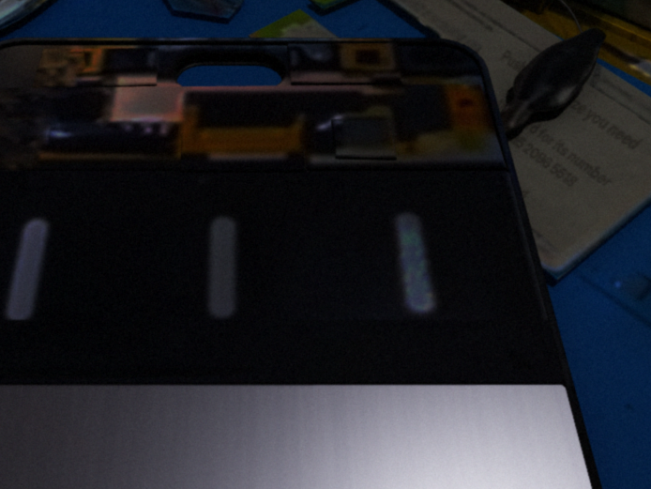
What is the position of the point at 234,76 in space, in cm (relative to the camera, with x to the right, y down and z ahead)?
(-2.0, -3.6, 17.8)

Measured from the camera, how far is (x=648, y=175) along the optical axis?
164mm

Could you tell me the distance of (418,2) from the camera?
19.4 centimetres

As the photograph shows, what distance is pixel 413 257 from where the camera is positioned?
0.102 m

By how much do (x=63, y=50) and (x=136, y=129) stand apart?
0.069 ft

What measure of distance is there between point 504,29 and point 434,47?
0.224ft

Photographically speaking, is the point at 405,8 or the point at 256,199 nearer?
the point at 256,199

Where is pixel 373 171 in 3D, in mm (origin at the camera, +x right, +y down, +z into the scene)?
(6, -10, 110)

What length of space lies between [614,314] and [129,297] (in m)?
0.088

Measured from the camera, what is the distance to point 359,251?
10.2 centimetres

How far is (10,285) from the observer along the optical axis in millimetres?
95

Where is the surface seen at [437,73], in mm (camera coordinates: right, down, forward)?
(16, -25, 124)

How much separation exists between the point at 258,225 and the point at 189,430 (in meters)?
0.028

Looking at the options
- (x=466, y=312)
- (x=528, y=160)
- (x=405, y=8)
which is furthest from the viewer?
(x=405, y=8)

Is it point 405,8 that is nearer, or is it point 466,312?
point 466,312

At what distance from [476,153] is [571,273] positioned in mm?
48

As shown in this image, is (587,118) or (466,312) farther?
(587,118)

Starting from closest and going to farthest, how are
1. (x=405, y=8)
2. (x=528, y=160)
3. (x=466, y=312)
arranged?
(x=466, y=312), (x=528, y=160), (x=405, y=8)

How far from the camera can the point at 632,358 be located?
0.141 metres

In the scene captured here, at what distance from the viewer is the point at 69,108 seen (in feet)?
0.372

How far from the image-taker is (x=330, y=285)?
98 mm

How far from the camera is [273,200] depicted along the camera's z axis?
0.106 m
